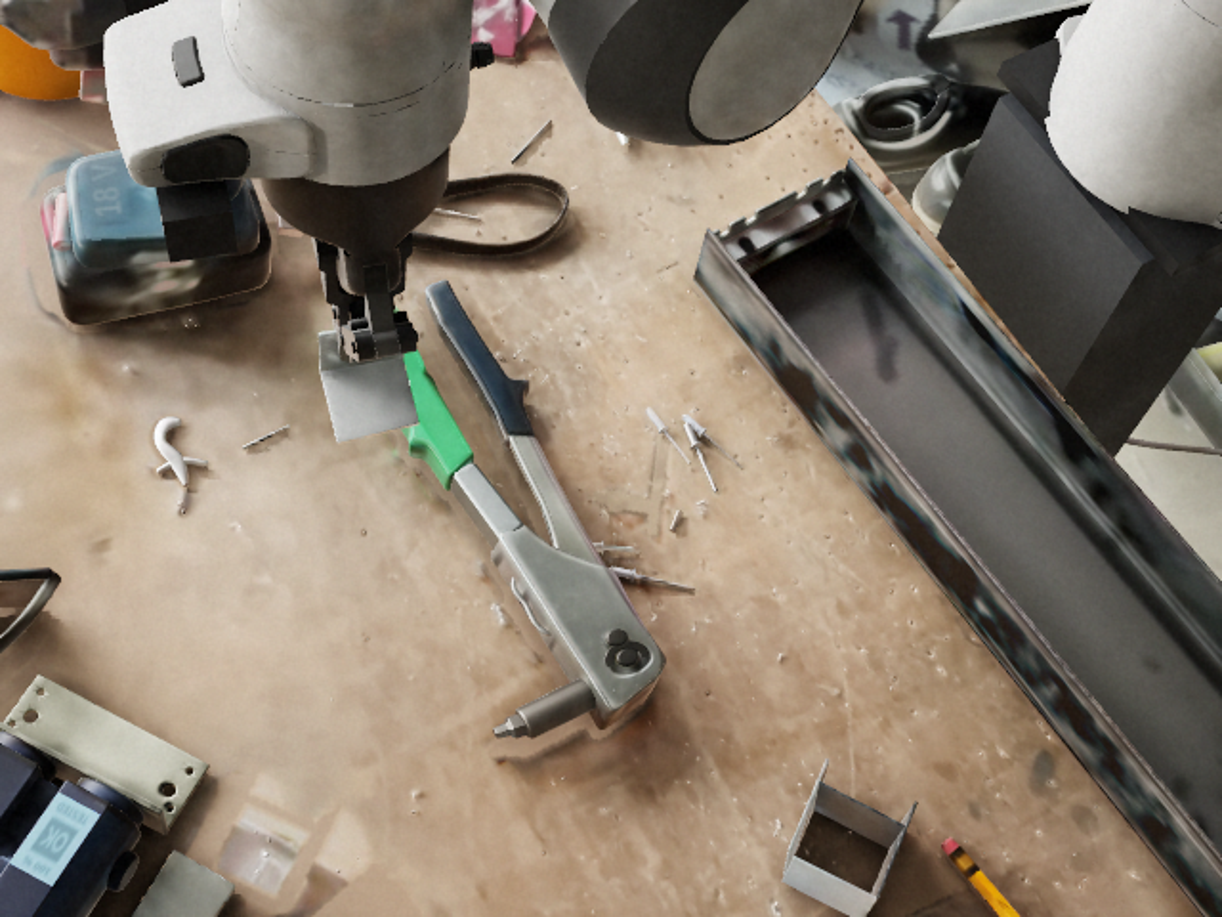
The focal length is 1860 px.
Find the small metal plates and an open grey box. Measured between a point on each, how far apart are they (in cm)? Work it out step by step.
Small metal plates: pixel (380, 409), depth ≈ 85.4 cm
Open grey box: pixel (821, 797), depth ≈ 88.1 cm
Offset in the image plane ≈ 27.6 cm
Depth offset = 88.1 − 85.4 = 2.7 cm
Distance = √(offset in the image plane² + depth offset²) = √(27.6² + 2.7²) = 27.7 cm
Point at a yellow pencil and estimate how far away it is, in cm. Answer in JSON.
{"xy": [1001, 908], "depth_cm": 87.5}
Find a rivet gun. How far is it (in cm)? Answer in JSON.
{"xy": [585, 589], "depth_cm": 90.8}
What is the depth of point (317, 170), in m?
0.671
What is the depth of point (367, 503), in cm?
95.0
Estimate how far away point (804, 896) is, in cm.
87.4
